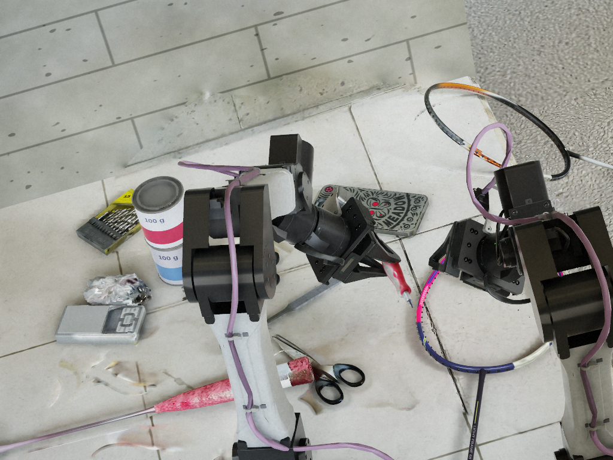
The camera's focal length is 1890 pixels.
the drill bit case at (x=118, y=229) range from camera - 2.75 m.
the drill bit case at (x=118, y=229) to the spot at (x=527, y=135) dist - 0.87 m.
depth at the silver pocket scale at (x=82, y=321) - 2.61 m.
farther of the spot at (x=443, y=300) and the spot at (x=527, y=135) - The spot at (x=527, y=135).
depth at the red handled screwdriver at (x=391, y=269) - 2.43 m.
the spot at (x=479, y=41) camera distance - 3.54 m.
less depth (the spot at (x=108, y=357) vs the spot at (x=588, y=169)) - The spot at (x=108, y=357).
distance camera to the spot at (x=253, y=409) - 2.13 m.
